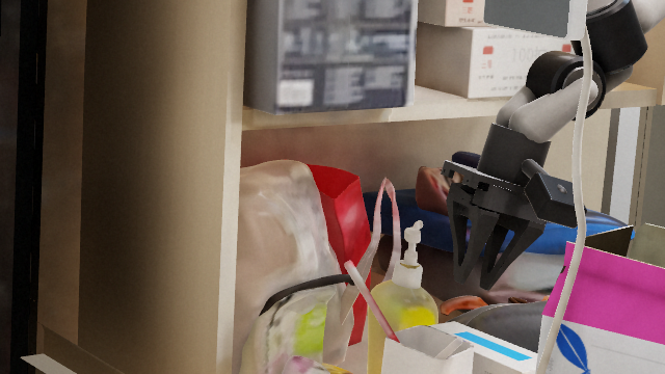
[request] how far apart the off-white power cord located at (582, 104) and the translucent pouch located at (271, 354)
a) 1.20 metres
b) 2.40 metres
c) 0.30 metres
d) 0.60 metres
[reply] d)
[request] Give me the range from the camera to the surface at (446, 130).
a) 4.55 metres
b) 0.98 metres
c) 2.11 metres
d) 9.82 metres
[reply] c)
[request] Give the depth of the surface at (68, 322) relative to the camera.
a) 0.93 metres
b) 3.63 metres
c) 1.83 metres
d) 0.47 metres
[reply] c)
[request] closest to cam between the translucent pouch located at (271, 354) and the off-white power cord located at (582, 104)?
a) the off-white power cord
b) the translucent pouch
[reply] a)
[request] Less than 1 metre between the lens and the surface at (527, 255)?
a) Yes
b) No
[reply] b)
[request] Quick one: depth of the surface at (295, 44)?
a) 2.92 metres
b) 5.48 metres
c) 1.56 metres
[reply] c)
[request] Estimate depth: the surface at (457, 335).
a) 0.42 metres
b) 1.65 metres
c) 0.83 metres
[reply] b)
